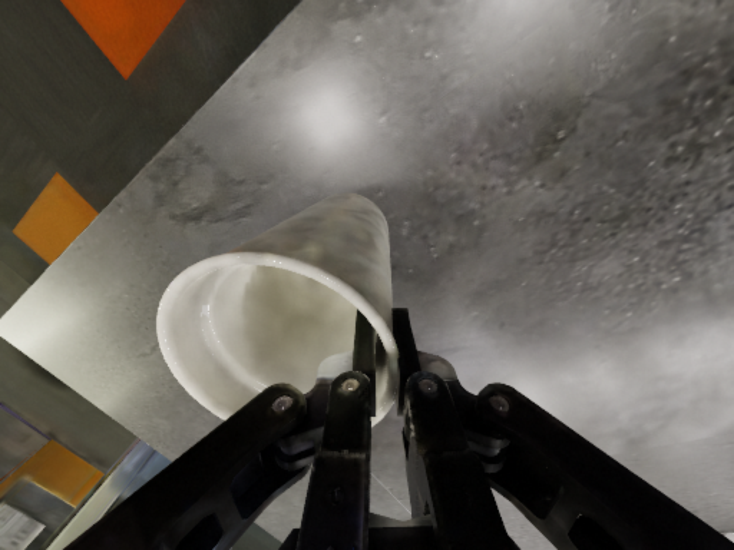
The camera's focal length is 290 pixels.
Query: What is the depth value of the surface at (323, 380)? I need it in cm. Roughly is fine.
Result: ~9 cm
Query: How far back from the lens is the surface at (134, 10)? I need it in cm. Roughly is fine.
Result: ~104 cm
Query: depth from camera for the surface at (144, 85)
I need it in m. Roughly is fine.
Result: ~1.15 m
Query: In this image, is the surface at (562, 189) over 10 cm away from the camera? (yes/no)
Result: Yes
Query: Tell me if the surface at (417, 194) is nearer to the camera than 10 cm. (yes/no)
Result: No
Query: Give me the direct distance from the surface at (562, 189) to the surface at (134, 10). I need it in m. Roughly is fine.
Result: ~1.57 m
